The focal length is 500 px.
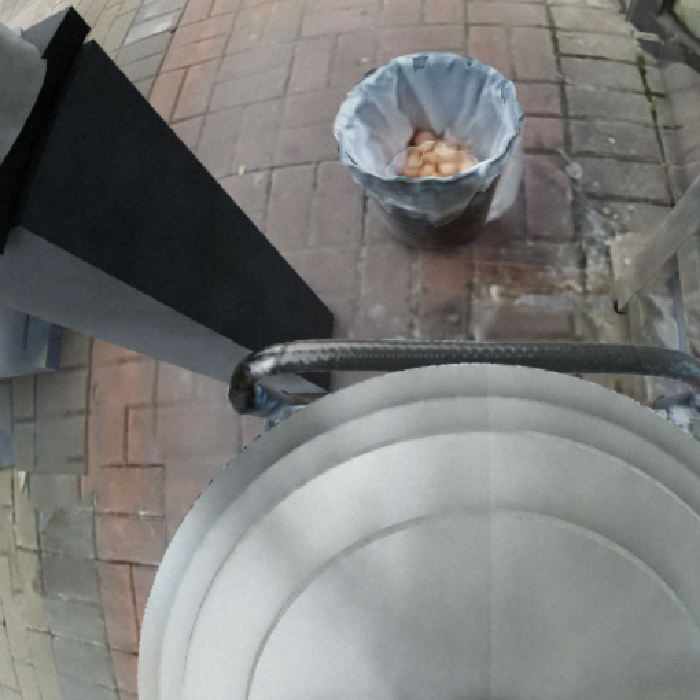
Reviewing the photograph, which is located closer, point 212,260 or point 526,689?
point 526,689

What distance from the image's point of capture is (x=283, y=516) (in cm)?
15.6

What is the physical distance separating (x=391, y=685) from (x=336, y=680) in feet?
0.054

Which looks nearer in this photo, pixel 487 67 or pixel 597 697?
pixel 597 697

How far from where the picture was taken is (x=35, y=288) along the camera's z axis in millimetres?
337

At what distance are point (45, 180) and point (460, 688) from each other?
32.3 centimetres

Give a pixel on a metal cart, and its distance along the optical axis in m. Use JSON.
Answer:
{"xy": [264, 361], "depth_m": 0.299}

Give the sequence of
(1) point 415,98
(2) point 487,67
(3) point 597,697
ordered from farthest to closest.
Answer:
(1) point 415,98
(2) point 487,67
(3) point 597,697

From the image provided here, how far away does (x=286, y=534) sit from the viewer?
152 mm

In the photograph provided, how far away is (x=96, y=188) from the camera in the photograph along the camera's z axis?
0.991ft

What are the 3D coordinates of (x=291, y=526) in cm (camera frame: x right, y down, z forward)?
(-2.0, 5.5, 15.3)

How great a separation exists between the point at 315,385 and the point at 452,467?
0.652 metres

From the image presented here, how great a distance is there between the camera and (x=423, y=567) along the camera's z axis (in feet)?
0.431

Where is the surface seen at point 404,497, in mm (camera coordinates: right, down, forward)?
(16, 45, 147)

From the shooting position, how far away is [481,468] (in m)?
0.147

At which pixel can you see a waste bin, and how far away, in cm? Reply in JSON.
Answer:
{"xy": [417, 107], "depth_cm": 77.5}

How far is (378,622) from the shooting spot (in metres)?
0.127

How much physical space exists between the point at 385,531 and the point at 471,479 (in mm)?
31

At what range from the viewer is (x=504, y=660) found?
0.370ft
